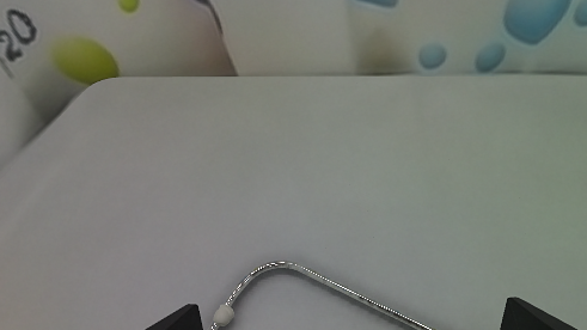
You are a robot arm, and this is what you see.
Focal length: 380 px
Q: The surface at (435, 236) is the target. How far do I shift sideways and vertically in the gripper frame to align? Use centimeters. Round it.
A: It's 6 centimeters right and 5 centimeters down in the gripper's frame.
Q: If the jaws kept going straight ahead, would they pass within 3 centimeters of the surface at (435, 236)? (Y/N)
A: N
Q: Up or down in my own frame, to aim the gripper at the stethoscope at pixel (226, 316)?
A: Move down.
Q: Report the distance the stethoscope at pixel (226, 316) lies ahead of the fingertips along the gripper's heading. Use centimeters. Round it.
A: Still 7 centimeters.
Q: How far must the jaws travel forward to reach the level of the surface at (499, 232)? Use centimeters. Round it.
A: Around 13 centimeters to go.
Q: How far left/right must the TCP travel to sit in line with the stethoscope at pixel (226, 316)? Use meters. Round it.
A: Probably 0.07 meters left.
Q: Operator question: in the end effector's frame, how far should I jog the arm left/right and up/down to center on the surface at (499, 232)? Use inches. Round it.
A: It's 4 inches right and 2 inches down.
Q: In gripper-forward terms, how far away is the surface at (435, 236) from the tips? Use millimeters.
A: The surface at (435, 236) is 128 millimeters ahead.
